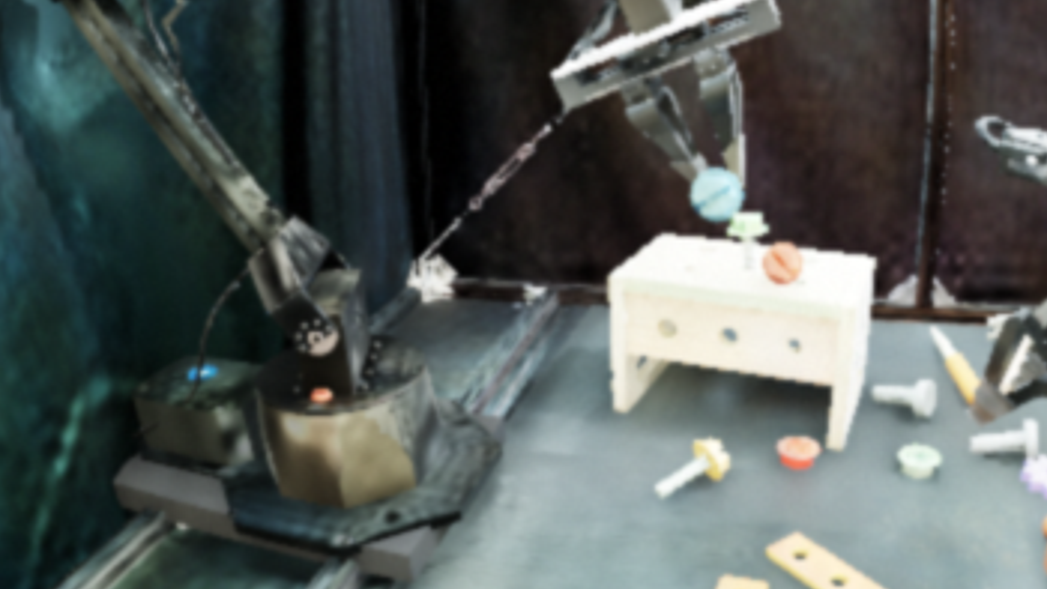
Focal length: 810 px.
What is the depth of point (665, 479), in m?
0.584
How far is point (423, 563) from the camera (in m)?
0.495
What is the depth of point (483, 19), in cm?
90.2
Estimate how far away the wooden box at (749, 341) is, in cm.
68.0
